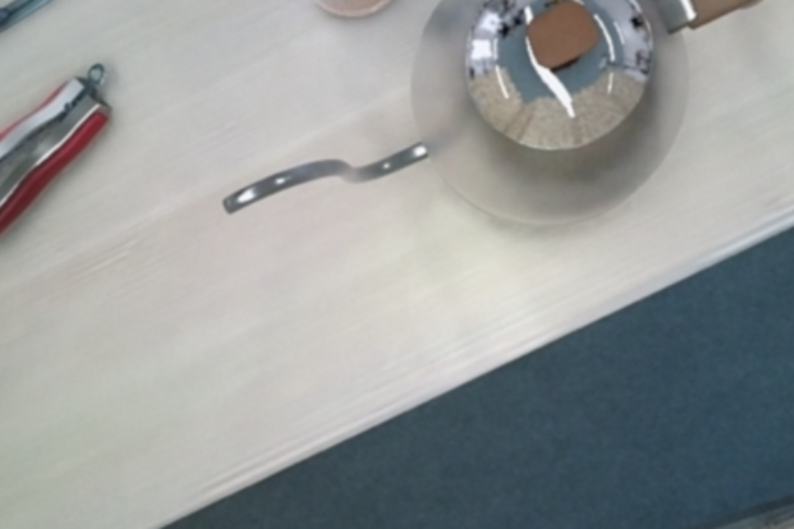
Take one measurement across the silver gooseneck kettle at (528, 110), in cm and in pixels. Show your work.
Physical span ~ 13.2 cm
Endpoints: (435, 10), (617, 206)
Apparent span = sqrt((617 - 435)**2 + (206 - 10)**2) = 267 px
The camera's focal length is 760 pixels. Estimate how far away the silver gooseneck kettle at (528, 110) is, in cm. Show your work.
Distance = focal length * physical span / apparent span = 760 * 13.2 / 267 = 37.6 cm
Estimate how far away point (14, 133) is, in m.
0.46
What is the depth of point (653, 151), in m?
0.36
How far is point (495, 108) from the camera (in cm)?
31.3
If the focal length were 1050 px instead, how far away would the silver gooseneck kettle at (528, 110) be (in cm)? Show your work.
Distance = focal length * physical span / apparent span = 1050 * 13.2 / 267 = 51.9 cm
